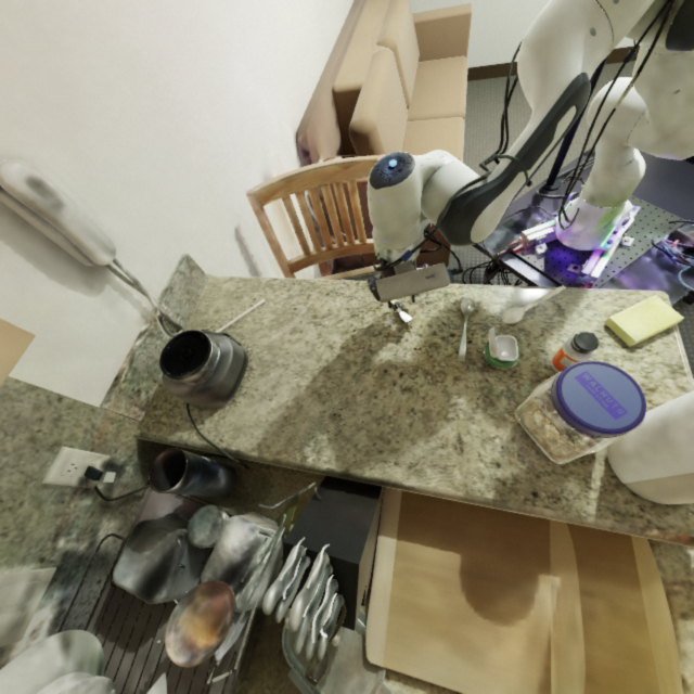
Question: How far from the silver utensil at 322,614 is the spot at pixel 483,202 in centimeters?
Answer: 63

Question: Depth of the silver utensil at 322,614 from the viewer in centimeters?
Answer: 45

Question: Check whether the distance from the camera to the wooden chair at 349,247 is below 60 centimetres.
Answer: no

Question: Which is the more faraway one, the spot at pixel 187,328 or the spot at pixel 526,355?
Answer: spot at pixel 187,328

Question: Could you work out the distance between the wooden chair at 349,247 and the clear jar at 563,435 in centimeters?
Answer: 100

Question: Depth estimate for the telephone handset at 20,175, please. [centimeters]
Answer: 51

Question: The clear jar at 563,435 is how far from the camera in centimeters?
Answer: 51

